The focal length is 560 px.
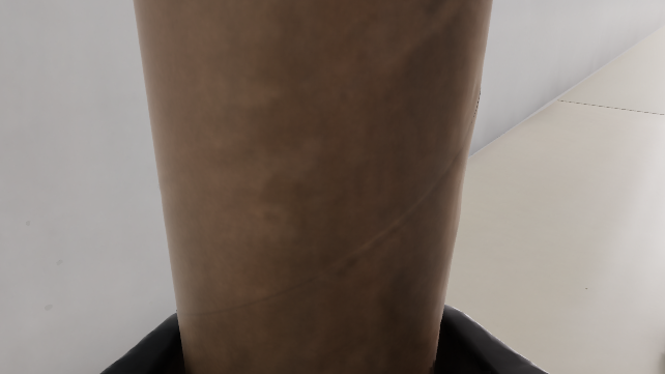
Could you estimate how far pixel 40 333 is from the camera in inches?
10.12

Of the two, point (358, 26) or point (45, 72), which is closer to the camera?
point (358, 26)

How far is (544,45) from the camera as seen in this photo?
74.9 centimetres

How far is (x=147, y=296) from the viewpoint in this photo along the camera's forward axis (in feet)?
1.00

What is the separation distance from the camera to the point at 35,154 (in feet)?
0.78

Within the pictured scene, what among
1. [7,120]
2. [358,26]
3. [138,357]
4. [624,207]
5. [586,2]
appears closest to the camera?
[358,26]

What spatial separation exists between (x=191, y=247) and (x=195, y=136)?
0.059ft

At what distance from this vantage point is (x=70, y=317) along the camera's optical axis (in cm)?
26.9

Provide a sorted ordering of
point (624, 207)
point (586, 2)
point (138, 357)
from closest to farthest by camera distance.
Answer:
point (138, 357) < point (624, 207) < point (586, 2)

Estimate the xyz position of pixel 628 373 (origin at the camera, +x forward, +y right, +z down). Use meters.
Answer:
(0.326, 0.170, 0.108)

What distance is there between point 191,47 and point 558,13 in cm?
79.1

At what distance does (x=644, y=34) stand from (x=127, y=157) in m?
1.27

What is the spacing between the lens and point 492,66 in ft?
2.06

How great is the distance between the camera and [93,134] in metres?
0.26

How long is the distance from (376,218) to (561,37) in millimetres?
816

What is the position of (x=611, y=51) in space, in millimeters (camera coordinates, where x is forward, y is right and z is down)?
(1052, 495, -239)

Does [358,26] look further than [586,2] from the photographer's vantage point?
No

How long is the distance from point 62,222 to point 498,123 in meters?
0.55

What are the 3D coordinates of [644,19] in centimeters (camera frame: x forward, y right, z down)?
(120.8, 63.1, -33.7)

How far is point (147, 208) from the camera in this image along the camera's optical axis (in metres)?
0.29

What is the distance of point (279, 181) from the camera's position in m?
0.07

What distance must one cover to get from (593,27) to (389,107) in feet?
3.16
